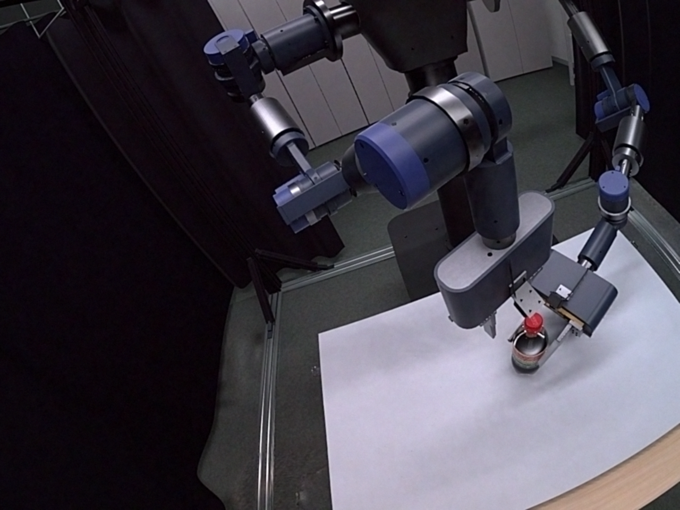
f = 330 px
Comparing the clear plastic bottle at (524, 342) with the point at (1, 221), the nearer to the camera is the clear plastic bottle at (524, 342).
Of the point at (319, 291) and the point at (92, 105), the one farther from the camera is the point at (319, 291).
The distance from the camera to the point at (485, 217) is 264 mm.
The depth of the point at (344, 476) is 510 mm.
